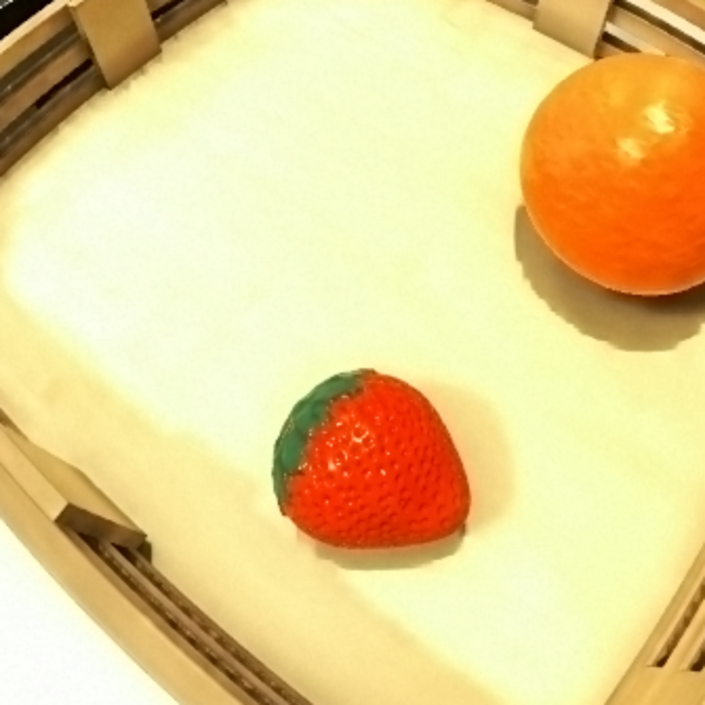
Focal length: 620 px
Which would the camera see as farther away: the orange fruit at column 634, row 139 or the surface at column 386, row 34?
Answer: The surface at column 386, row 34.
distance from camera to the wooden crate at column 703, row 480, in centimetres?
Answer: Roughly 16.1 cm.
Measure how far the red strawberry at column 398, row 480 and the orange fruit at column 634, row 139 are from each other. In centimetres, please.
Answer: Roughly 9.7 cm.
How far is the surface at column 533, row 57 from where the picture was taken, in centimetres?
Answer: Roughly 23.7 cm.
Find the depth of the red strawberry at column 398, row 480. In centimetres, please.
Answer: Roughly 13.0 cm.
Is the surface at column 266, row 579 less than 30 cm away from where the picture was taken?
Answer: Yes.
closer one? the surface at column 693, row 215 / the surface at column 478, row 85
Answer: The surface at column 693, row 215.
